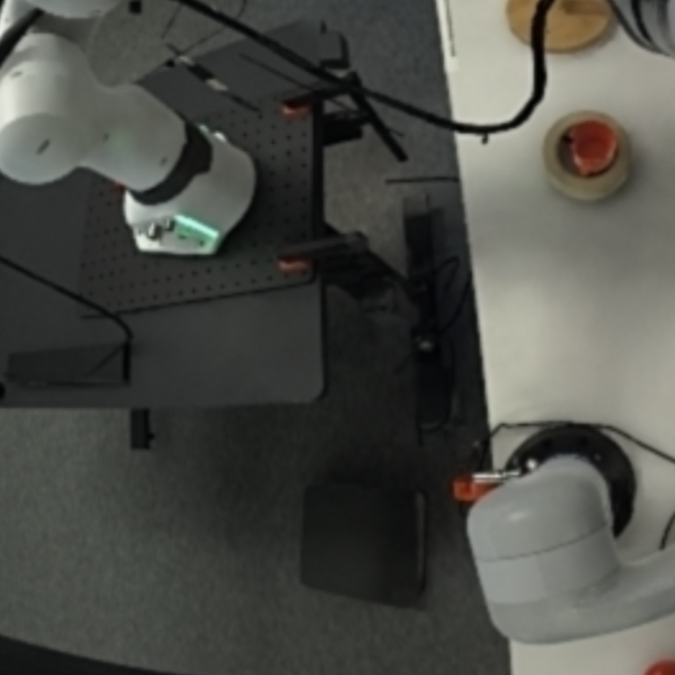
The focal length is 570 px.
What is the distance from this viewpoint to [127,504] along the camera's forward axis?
1.905 metres

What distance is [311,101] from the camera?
2.434 feet

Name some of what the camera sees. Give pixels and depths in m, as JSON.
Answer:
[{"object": "roll tape", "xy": [599, 186], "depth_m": 0.613}]

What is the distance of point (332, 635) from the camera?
5.017 ft

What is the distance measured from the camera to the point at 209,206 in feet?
2.363

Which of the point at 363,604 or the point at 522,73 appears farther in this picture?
the point at 363,604

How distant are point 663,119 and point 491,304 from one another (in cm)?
33.7

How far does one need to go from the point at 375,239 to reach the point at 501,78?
0.932 m

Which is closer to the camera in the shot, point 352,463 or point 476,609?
point 476,609

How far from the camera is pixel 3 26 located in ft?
1.460

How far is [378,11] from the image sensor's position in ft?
5.768

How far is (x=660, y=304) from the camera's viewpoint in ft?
1.939

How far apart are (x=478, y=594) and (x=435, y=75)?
1.527 meters

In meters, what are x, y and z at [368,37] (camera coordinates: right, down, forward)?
(0.084, -1.022, 1.757)

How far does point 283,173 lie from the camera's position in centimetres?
76.0

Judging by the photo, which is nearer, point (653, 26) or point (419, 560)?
point (653, 26)

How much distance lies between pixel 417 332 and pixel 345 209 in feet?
1.581

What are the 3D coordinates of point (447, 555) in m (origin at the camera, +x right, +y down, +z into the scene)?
(0.275, 0.586, 1.426)
